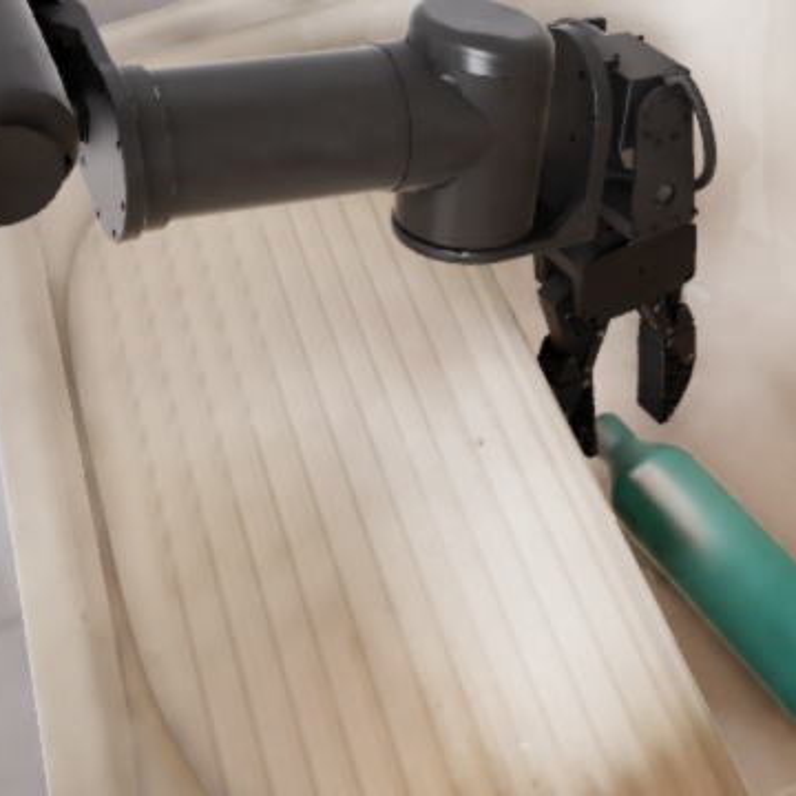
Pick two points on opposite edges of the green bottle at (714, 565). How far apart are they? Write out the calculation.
Real size ≈ 6.3 cm
Opposite edges: (683, 596), (760, 522)
Size in pixels = √((760 - 683)² + (596 - 522)²) = 107 px
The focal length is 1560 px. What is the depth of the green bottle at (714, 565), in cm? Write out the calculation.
Depth = focal length · real size / size in pixels = 1560 · 6.3 / 107 = 91.9 cm
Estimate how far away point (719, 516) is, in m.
0.919
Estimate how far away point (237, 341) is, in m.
0.846
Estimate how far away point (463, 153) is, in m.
0.767
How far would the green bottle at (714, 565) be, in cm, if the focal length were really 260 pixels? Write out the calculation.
Depth = focal length · real size / size in pixels = 260 · 6.3 / 107 = 15.3 cm
